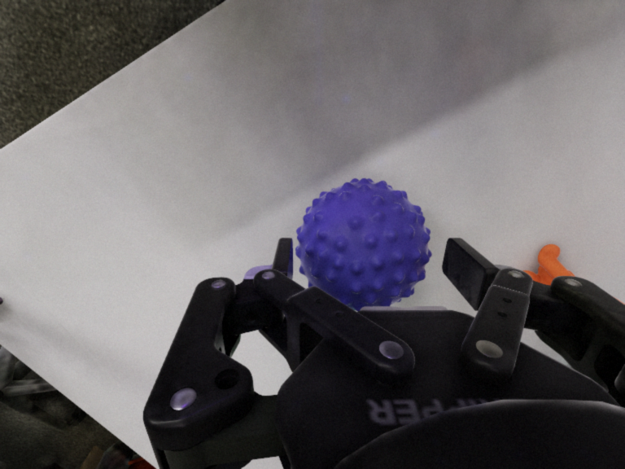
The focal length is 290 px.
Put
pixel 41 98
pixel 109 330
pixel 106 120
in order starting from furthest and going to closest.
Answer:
pixel 41 98 > pixel 109 330 > pixel 106 120

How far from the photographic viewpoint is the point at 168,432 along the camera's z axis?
0.060 m

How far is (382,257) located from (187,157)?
153mm

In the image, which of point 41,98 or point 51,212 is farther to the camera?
point 41,98

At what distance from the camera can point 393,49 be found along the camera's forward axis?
18.2cm

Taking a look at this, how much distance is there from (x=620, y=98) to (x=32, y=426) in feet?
6.635

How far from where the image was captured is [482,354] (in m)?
0.072

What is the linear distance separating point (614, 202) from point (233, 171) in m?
0.293

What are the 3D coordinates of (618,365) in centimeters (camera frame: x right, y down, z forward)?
(10.1, 4.3, 9.5)

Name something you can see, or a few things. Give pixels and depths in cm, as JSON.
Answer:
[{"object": "purple ball", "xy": [359, 259], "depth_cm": 14.9}]

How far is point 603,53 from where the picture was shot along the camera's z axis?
185 mm

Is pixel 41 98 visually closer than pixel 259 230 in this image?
No

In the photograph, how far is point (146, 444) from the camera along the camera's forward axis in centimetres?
33.5

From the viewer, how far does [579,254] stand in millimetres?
243

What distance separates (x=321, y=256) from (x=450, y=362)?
0.087 meters

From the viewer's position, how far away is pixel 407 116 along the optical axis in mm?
198

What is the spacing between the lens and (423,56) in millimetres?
184

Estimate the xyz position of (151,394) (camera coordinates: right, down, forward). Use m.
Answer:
(-0.037, 0.037, 0.066)
